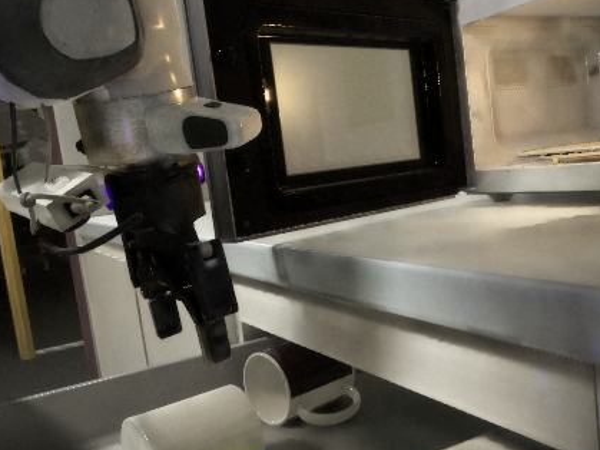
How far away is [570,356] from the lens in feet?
1.124

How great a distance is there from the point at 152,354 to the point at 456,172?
673mm

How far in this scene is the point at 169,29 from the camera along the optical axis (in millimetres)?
520

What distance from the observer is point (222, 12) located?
628 mm

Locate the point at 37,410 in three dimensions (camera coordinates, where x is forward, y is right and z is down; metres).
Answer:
(0.762, -0.268, 0.192)

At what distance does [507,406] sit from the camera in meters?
0.429

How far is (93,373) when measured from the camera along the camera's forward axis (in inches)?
76.47

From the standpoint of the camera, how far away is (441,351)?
48.7 centimetres

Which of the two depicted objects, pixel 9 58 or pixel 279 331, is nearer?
pixel 9 58

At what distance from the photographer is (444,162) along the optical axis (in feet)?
2.744

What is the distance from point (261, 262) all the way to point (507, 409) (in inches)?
13.46

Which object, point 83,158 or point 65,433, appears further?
point 83,158

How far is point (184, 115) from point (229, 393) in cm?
25.6

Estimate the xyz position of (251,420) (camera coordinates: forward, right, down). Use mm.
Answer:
(616, -41, 170)

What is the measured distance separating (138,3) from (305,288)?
0.269 meters

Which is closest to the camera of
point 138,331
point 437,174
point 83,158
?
point 437,174

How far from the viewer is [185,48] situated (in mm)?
1946
